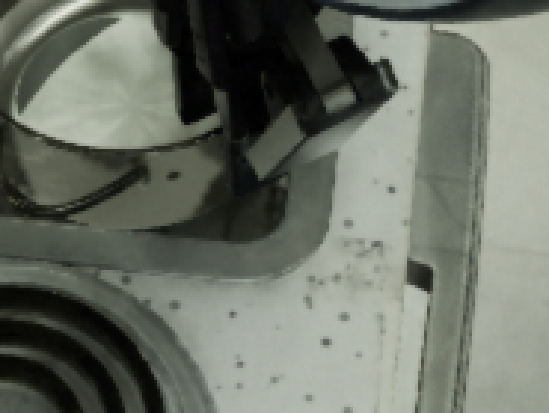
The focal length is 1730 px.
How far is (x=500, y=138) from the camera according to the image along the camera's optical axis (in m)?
1.27

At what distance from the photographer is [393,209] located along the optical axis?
1.813 feet

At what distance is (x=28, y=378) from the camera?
1.631ft

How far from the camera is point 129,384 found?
0.51 meters

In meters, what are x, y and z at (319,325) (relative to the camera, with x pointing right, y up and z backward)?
(0.014, -0.036, -0.529)

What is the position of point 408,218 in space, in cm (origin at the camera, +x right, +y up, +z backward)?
(4.2, -0.4, -55.1)

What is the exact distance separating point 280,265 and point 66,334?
0.07 m

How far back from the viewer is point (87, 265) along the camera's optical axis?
53.6cm

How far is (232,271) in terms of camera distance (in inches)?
21.05

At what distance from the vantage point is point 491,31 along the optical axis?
1.32 metres

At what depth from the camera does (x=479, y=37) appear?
131.8 cm

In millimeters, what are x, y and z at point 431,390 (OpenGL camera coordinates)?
(60, -71, -664)

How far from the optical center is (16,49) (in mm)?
665
